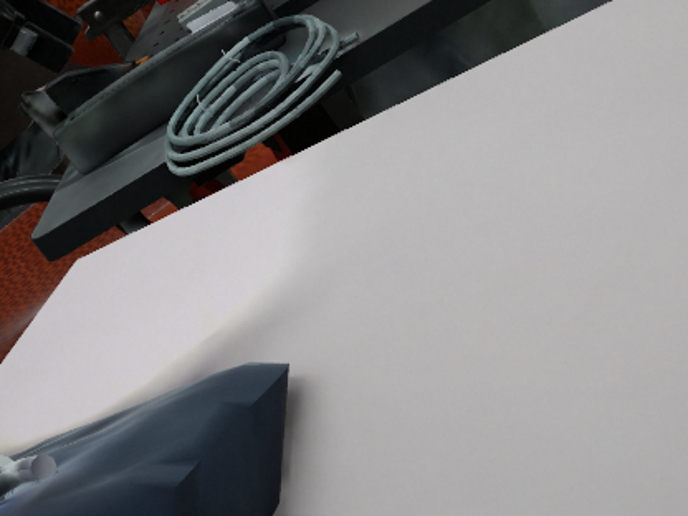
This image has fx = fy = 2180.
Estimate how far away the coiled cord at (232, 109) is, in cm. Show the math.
True size ≈ 14.1 cm
Edge pixels: (167, 164), (332, 26)
Size in the image = √((332 - 167)² + (164 - 26)²) = 215 px
Depth = focal length × true size / size in the image = 2180 × 14.1 / 215 = 143.0 cm
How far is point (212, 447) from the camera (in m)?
0.73
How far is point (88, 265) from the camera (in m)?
1.17
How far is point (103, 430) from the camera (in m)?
0.84
